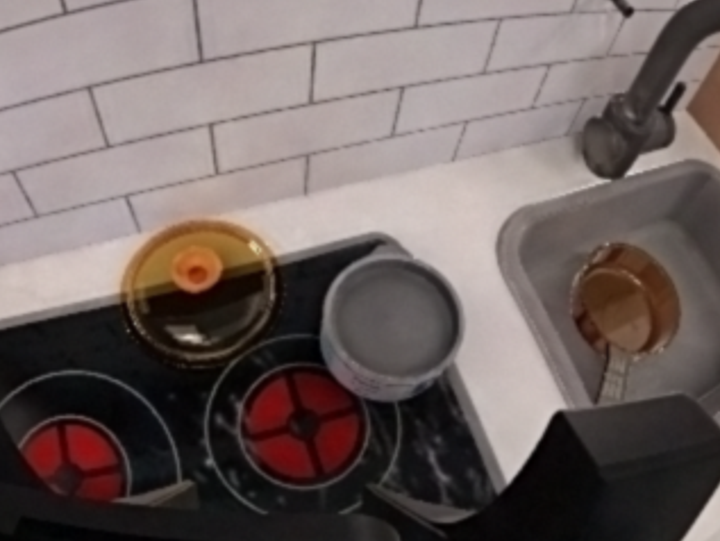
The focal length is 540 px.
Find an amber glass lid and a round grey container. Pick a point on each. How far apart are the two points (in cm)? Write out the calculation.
Amber glass lid: at (205, 303), depth: about 25.0 cm
Round grey container: at (394, 351), depth: about 23.4 cm
Gap in the image plane: about 8.9 cm
Depth gap = 25.0 - 23.4 = 1.6 cm
Distance = sqrt(gap in the image plane^2 + depth gap^2) = sqrt(8.9^2 + 1.6^2) = 9.0 cm
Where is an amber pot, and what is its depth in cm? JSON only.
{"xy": [625, 308], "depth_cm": 33.5}
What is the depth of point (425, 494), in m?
0.213
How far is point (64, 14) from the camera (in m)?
0.178
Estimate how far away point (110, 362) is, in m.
0.248
